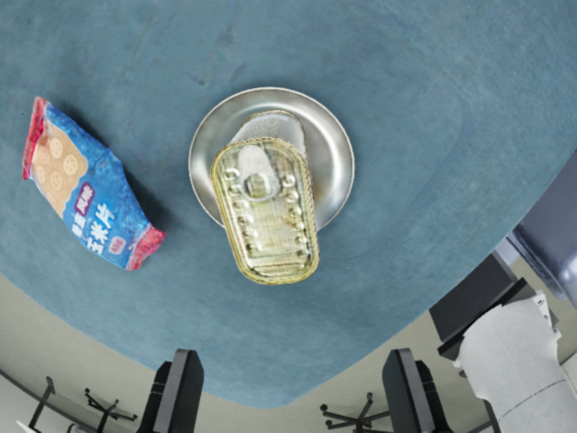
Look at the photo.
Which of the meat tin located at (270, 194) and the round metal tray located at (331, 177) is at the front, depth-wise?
The meat tin
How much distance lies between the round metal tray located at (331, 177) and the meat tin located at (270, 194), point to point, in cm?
10 centimeters
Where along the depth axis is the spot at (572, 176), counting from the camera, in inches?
13 inches
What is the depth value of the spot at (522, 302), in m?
0.32 meters
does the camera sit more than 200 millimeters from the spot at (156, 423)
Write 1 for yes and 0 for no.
0
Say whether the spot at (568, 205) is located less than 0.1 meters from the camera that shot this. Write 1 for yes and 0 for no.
0
